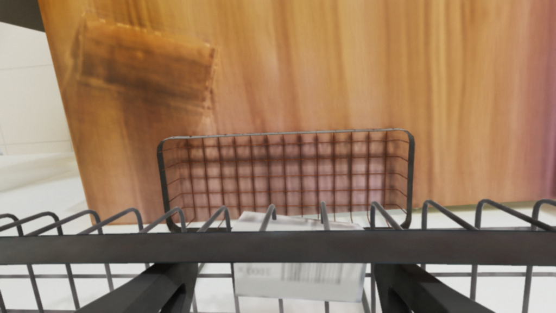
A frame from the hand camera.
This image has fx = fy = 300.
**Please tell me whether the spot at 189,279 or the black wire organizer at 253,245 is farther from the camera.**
the spot at 189,279

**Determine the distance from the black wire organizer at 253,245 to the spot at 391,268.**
1.9 inches

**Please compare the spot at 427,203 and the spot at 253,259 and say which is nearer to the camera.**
the spot at 253,259

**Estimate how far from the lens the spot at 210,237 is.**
3.4 inches

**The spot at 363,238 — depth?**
3.2 inches

